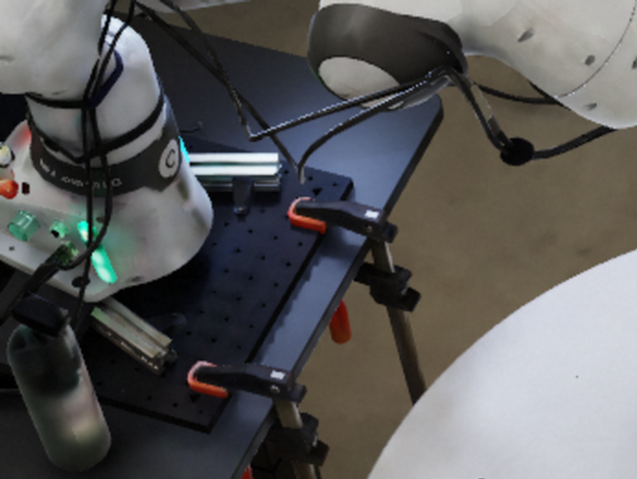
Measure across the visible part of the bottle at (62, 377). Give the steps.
True size ~ 5.8 cm
Endpoints: (20, 392), (86, 369)
Apparent size = sqrt((86 - 20)**2 + (392 - 369)**2) = 70 px
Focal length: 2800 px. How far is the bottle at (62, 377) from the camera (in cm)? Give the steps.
Distance from the camera = focal length * true size / apparent size = 2800 * 5.8 / 70 = 232.0 cm
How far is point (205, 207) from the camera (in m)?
2.54
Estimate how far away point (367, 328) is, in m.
3.65
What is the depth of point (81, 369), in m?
2.36
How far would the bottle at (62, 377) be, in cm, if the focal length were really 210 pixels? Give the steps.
Distance from the camera = focal length * true size / apparent size = 210 * 5.8 / 70 = 17.4 cm
